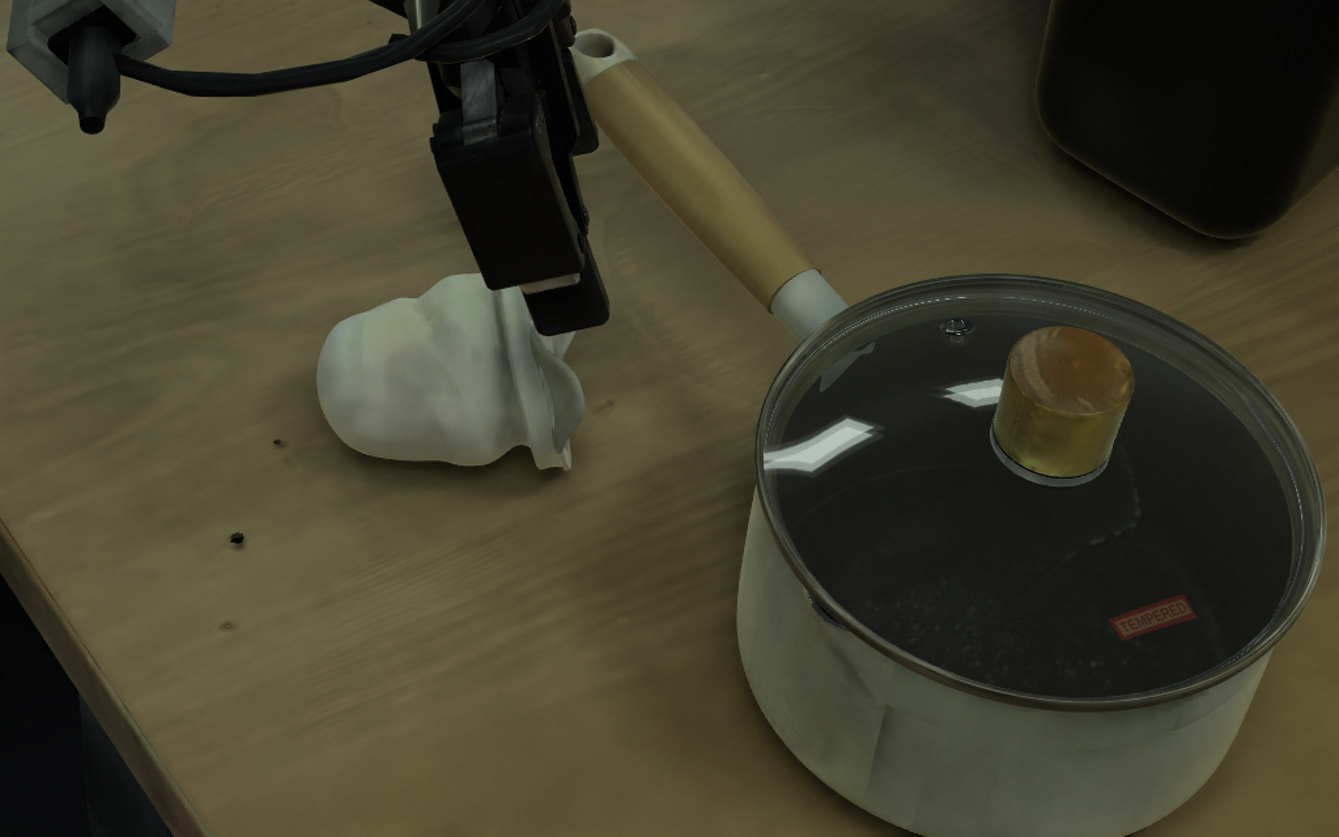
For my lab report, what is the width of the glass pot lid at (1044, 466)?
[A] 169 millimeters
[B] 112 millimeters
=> A
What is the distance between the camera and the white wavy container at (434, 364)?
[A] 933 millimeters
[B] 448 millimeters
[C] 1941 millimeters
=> A
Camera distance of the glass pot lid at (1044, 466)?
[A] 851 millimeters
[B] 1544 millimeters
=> A
